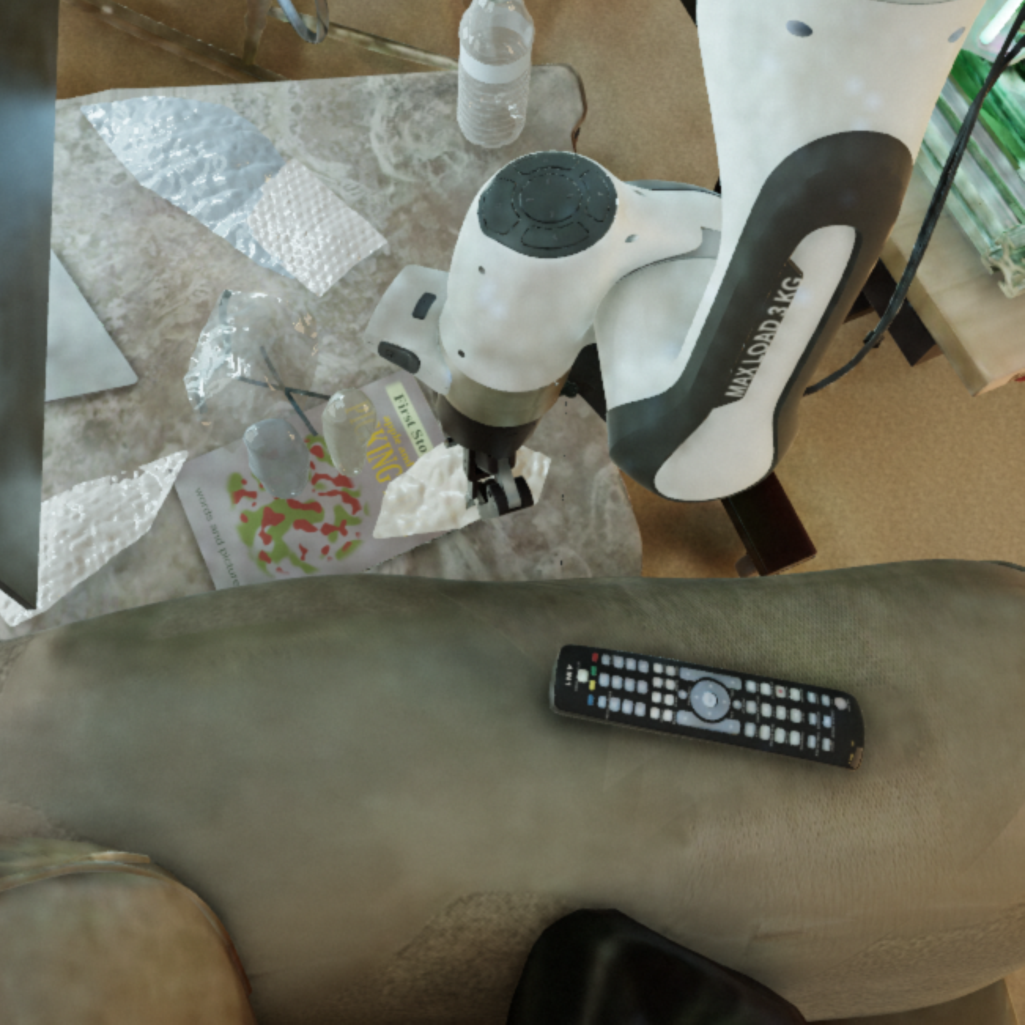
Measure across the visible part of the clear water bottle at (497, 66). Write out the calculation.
Actual size ≈ 6.4 cm
Endpoints: (458, 65), (530, 68)
Size in the image = √((530 - 458)² + (68 - 65)²) = 72 px
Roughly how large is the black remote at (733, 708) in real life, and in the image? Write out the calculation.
Actual size ≈ 20.4 cm
Endpoints: (551, 674), (864, 733)
Size in the image = √((864 - 551)² + (733 - 674)²) = 319 px
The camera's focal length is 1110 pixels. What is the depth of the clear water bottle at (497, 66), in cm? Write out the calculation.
Depth = focal length · actual size / size in the image = 1110 · 6.4 / 72 = 98.7 cm
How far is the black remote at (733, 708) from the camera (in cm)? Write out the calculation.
Depth = focal length · actual size / size in the image = 1110 · 20.4 / 319 = 71.0 cm
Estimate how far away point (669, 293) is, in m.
0.592
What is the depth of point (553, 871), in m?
0.712
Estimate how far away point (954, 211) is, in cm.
84.8
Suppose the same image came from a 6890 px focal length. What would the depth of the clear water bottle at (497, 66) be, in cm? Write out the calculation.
Depth = focal length · actual size / size in the image = 6890 · 6.4 / 72 = 612.4 cm
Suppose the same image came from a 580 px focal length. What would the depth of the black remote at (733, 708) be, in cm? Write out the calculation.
Depth = focal length · actual size / size in the image = 580 · 20.4 / 319 = 37.1 cm
